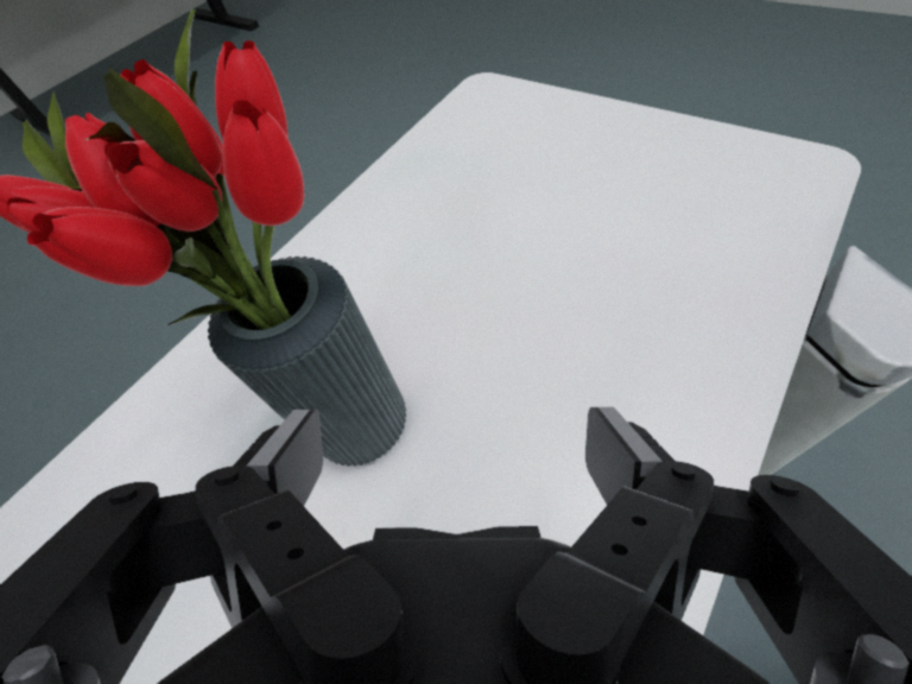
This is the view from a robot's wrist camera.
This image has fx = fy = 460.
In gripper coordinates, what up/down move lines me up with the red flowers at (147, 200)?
Go 0.075 m up.
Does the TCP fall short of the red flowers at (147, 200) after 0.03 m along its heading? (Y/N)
Y
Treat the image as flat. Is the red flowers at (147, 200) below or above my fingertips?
The red flowers at (147, 200) appears above the fingertips in the image.
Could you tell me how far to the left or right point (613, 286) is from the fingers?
0.180 m to the right.
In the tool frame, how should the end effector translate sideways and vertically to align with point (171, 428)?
The gripper should go 0.295 m to the left and 0.142 m down.
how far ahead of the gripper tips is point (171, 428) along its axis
I'd say 0.304 m.
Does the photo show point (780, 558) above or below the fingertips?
In the photo, point (780, 558) is below the fingertips.
